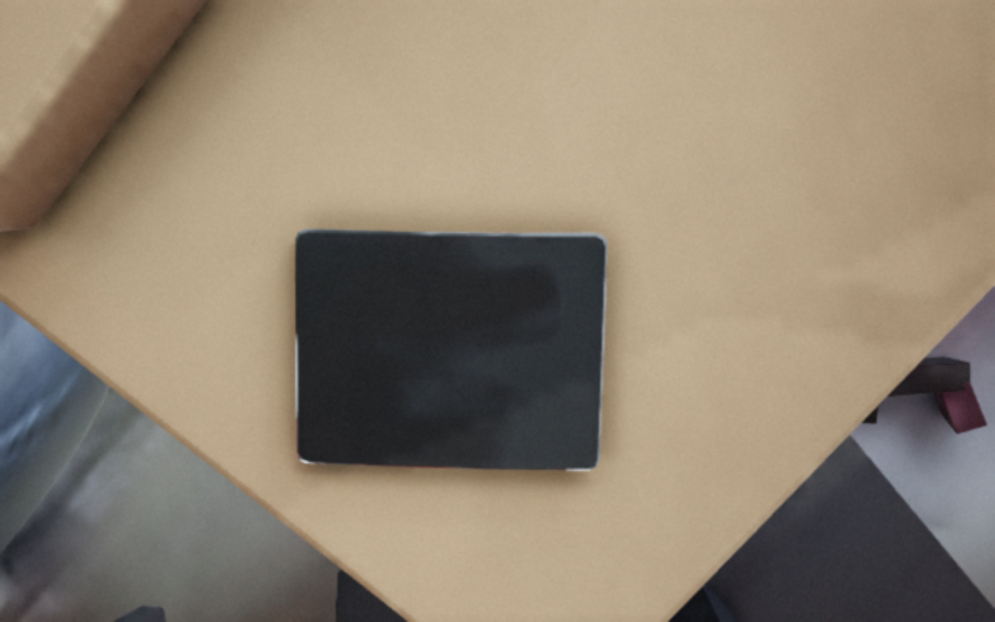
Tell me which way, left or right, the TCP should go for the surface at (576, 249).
For the surface at (576, 249), it's right.
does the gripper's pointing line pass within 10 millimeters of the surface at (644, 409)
no
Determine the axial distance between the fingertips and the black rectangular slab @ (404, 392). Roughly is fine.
8 centimeters more.
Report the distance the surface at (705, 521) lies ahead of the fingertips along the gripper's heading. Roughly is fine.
That'd be 8 centimeters.
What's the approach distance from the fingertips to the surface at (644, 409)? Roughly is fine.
Something like 8 centimeters.
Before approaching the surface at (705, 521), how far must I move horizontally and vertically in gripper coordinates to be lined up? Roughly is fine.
Move the gripper 5 centimeters to the right and 3 centimeters down.
